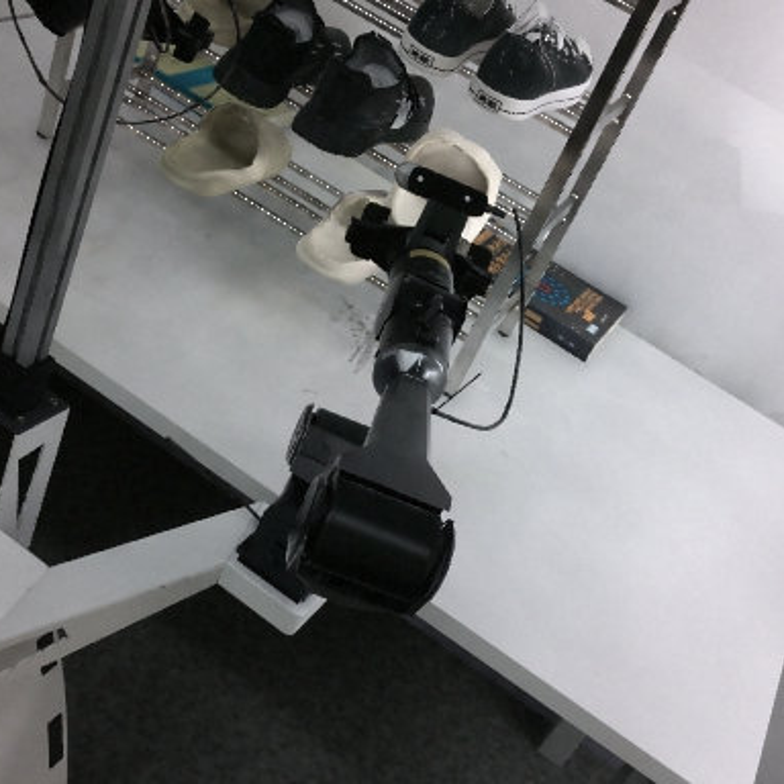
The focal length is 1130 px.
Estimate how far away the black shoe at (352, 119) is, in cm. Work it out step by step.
True size ≈ 14.5 cm
Opposite edges: (321, 151), (406, 66)
Apparent size = √((406 − 321)² + (151 − 66)²) = 120 px
Depth = focal length × true size ÷ apparent size = 1130 × 14.5 ÷ 120 = 136.5 cm
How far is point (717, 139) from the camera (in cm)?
160.7
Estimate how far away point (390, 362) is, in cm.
84.1
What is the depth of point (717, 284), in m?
1.684
